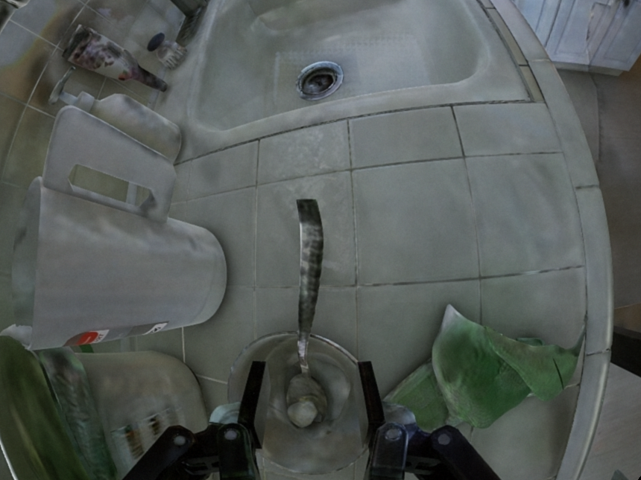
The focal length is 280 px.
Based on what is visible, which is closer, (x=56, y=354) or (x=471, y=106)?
(x=56, y=354)

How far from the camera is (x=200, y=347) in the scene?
0.30 metres

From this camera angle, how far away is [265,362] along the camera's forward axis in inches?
4.77

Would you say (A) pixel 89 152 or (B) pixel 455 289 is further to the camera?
(B) pixel 455 289

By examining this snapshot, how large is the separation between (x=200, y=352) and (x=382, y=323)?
0.707 feet

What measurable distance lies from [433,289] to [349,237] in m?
0.09

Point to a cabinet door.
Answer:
(562, 50)

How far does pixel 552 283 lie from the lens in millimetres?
187

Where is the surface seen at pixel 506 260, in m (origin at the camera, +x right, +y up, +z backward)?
(0.161, -0.018, -0.206)

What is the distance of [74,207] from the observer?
14.0 cm

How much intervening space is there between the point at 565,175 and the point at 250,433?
0.31 m

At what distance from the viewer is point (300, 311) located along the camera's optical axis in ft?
0.61

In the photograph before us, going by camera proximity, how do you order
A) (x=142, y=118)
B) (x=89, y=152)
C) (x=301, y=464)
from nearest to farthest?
1. (x=89, y=152)
2. (x=301, y=464)
3. (x=142, y=118)

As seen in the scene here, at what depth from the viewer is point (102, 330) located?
158mm

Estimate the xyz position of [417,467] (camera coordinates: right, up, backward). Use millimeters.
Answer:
(38, -89, -79)

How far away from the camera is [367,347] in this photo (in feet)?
0.78

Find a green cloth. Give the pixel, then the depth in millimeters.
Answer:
(506, 371), 150 millimeters

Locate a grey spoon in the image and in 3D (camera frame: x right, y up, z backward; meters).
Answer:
(312, 392), at (-0.006, -0.138, -0.228)

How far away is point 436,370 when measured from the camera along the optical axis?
0.650 ft

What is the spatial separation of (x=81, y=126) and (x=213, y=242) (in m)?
0.19
